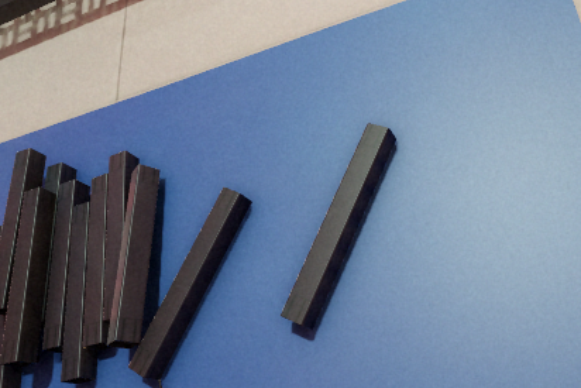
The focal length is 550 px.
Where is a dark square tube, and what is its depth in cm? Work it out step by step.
Location: (24, 337)
Edges: (17, 366), (42, 187)
Size in pixels = √((42 − 17)² + (366 − 187)²) = 181 px
Real size ≈ 16.9 cm
Distance = focal length × real size ÷ size in pixels = 550 × 16.9 ÷ 181 = 51.4 cm
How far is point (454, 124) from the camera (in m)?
0.445
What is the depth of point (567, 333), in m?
0.360
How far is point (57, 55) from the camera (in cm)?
69.6
